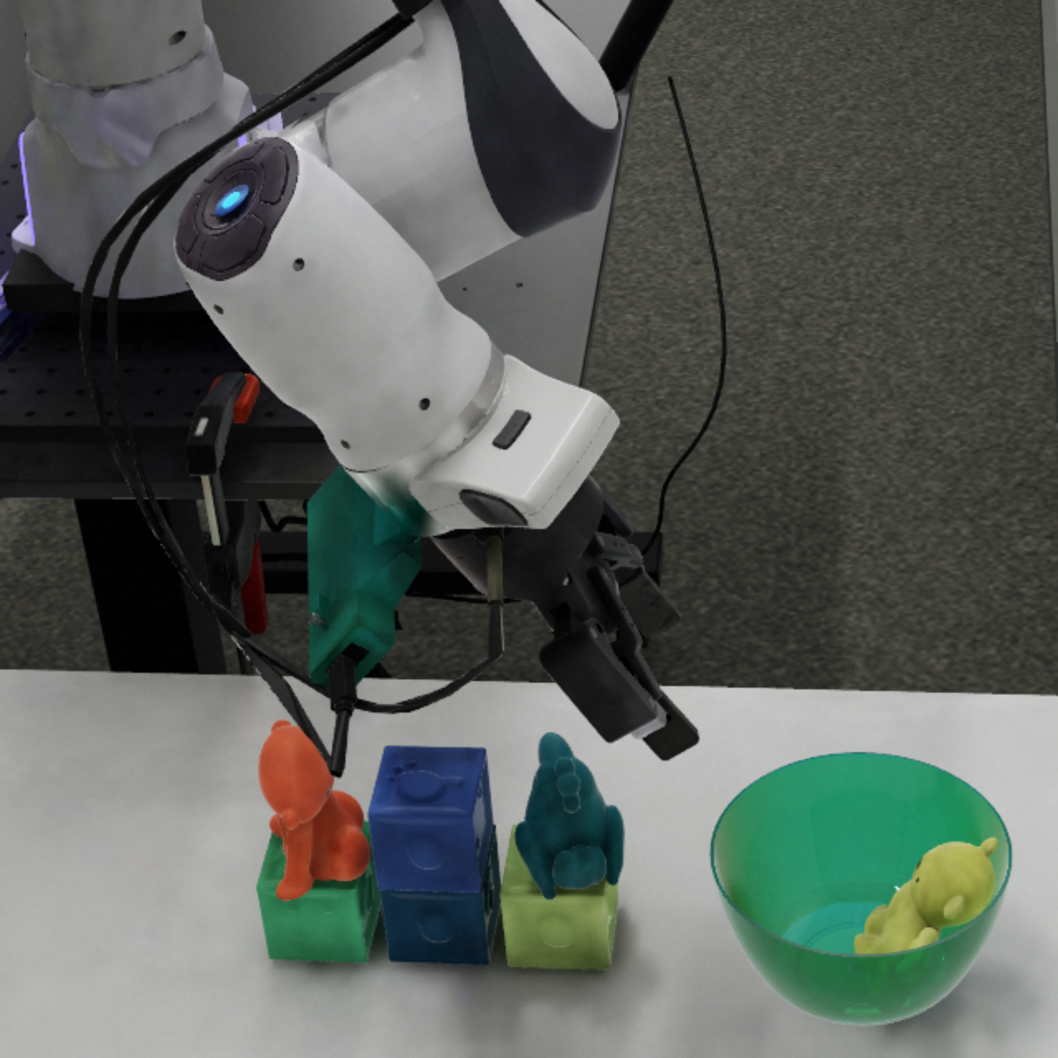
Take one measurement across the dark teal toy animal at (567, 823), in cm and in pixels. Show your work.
Real span: about 8.2 cm
Endpoints: (548, 732), (581, 889)
Span in the image = sqrt((581 - 548)^2 + (889 - 732)^2) = 160 px
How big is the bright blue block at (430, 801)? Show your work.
Real span: about 7.4 cm
Endpoints: (428, 890), (432, 747)
Span in the image = sqrt((432 - 428)^2 + (890 - 747)^2) = 143 px
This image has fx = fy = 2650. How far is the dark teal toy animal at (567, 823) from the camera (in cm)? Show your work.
Depth = focal length * real span / span in the image = 2650 * 8.2 / 160 = 135.8 cm
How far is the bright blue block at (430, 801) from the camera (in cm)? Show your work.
Depth = focal length * real span / span in the image = 2650 * 7.4 / 143 = 137.1 cm
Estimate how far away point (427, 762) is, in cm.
137.6
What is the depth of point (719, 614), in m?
2.668
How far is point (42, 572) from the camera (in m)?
2.813
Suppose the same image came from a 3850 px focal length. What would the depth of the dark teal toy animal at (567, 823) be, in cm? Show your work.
Depth = focal length * real span / span in the image = 3850 * 8.2 / 160 = 197.3 cm
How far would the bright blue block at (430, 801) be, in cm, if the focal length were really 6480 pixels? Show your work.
Depth = focal length * real span / span in the image = 6480 * 7.4 / 143 = 335.3 cm
